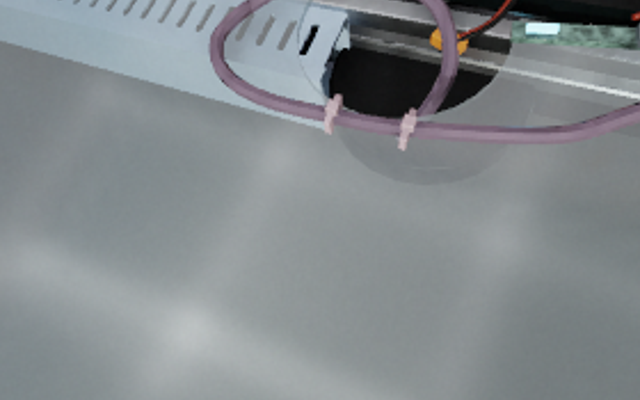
What's the distance from my viewpoint to the spot at pixel (222, 51)?
(A) 8 inches (B) 4 inches
Answer:
A
What's the distance from my viewpoint to the spot at pixel (346, 92)?
(A) 9 inches (B) 3 inches (C) 6 inches
Answer:
A
What's the distance from my viewpoint to the spot at pixel (403, 65)?
(A) 6 inches (B) 23 inches (C) 9 inches (D) 14 inches
Answer:
C
What's the distance from my viewpoint to the spot at pixel (332, 88)?
(A) 9 inches (B) 2 inches (C) 20 inches (D) 4 inches
Answer:
A
What's the distance from my viewpoint to the spot at pixel (341, 46)?
(A) 9 inches (B) 18 inches
Answer:
A
What's the distance from my viewpoint to the spot at pixel (300, 110)?
(A) 7 inches (B) 2 inches (C) 3 inches (D) 5 inches
Answer:
A
I'd like the distance from the camera to the spot at pixel (456, 129).
(A) 31 inches (B) 7 inches (C) 11 inches (D) 19 inches
Answer:
B
